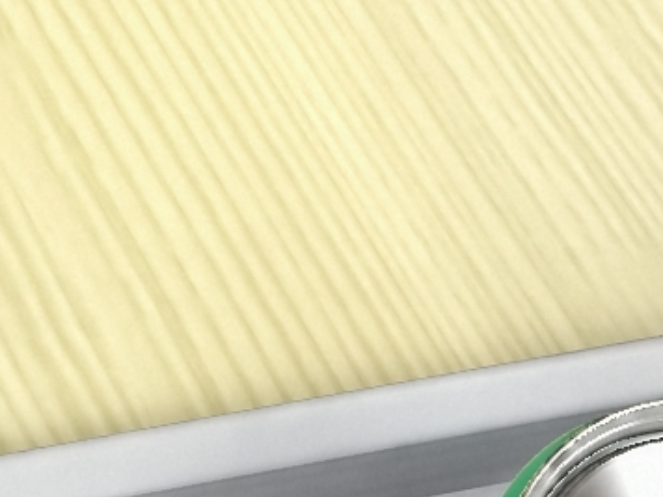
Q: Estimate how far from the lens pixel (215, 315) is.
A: 316 mm
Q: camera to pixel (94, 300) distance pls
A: 316 mm
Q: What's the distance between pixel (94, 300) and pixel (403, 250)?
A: 68 mm
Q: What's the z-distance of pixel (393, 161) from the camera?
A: 331 mm
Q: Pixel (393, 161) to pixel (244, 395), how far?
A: 64 mm
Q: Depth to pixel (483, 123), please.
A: 335 mm
